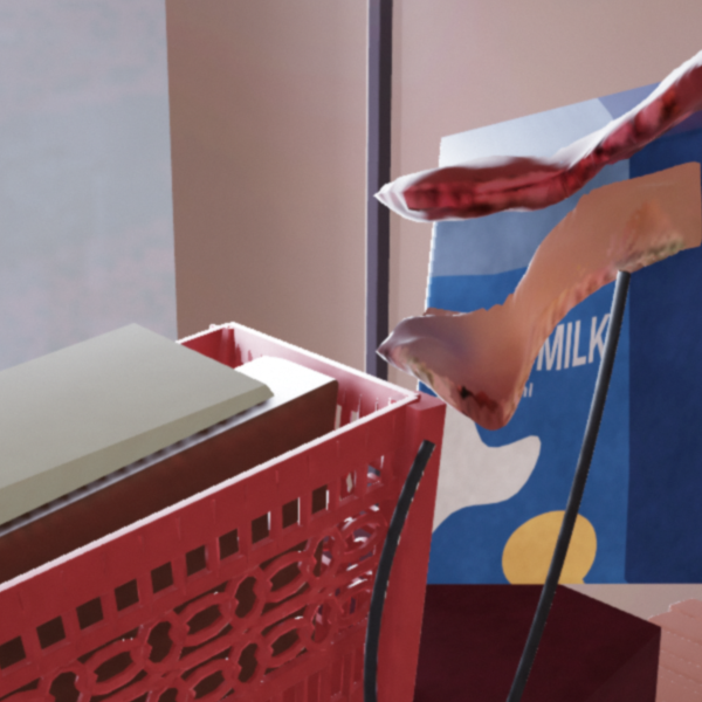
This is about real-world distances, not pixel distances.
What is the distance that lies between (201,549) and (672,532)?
0.503 ft

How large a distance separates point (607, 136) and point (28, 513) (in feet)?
0.572

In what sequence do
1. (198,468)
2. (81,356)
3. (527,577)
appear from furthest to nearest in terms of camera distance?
(527,577) → (81,356) → (198,468)

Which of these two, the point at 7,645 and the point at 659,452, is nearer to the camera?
the point at 7,645

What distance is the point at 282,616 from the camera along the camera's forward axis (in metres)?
0.313

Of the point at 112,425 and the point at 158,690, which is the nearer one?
the point at 158,690

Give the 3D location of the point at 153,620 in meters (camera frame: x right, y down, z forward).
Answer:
(-0.043, 0.059, 0.284)

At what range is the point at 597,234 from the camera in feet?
1.116

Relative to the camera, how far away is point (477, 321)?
34.7 centimetres

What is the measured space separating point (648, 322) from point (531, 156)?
5.8 centimetres

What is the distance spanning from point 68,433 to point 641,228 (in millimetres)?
155

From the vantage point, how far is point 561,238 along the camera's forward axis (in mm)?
348

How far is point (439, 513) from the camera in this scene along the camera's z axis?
398 millimetres

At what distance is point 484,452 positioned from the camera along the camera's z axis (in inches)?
15.31

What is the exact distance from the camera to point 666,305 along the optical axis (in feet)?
1.203

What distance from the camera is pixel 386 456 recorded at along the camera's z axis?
12.73 inches

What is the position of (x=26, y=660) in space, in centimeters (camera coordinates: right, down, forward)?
(-6.6, 6.3, 26.5)
